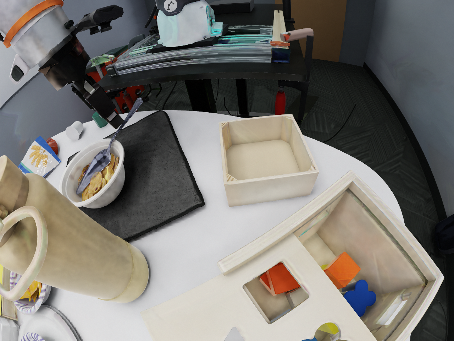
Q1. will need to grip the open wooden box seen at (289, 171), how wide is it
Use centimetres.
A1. 13.1

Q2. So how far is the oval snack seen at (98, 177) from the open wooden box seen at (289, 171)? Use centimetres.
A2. 33.8

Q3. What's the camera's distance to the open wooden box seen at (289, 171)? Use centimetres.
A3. 33.0

